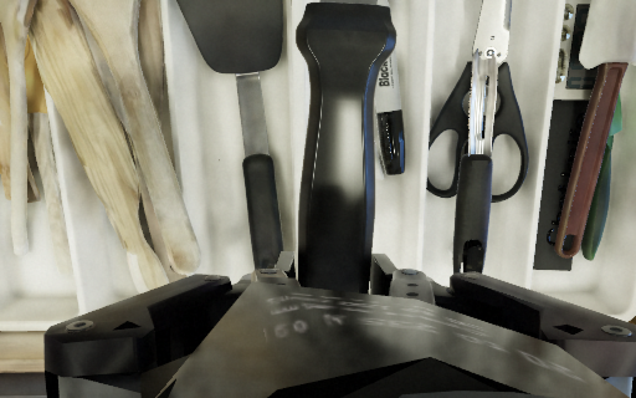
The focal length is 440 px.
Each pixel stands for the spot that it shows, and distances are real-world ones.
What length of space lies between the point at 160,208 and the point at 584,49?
33.3 centimetres

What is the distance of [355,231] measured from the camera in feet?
0.573

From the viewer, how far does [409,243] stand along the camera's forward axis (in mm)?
376

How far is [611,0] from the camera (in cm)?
30.9

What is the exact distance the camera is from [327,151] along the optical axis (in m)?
0.166

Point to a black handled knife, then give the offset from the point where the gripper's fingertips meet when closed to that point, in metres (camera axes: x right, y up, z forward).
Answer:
(332, 172), offset (-0.001, 0.044, -0.028)

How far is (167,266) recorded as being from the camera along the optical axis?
0.402 m

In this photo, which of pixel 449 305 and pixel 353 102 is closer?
pixel 449 305

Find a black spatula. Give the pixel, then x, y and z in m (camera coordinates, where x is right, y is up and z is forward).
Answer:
(250, 44), at (-0.052, 0.119, 0.341)

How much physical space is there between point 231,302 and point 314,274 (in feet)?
0.158

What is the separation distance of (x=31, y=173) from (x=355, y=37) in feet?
1.122

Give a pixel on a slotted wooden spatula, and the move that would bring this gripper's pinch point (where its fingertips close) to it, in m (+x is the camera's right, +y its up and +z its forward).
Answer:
(97, 18), offset (-0.153, 0.154, 0.097)

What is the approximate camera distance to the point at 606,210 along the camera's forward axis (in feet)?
1.260

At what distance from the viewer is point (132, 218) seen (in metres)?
0.371

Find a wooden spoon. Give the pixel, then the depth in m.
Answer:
(10, 9), 0.289 m

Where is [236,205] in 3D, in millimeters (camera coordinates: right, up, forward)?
(-73, -6, 395)

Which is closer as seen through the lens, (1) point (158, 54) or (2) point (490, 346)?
(2) point (490, 346)

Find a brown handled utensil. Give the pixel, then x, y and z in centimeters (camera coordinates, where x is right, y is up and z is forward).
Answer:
(608, 25), at (20.6, 12.3, 31.5)

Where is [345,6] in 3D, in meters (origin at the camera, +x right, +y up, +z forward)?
(0.010, 0.068, 0.157)

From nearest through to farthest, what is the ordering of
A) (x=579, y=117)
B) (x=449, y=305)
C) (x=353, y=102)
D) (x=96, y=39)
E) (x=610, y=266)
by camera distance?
(x=449, y=305)
(x=353, y=102)
(x=96, y=39)
(x=579, y=117)
(x=610, y=266)

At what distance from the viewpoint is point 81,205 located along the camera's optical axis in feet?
1.194

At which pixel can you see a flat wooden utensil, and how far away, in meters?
(103,137), 0.341 meters

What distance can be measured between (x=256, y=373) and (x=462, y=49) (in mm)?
373
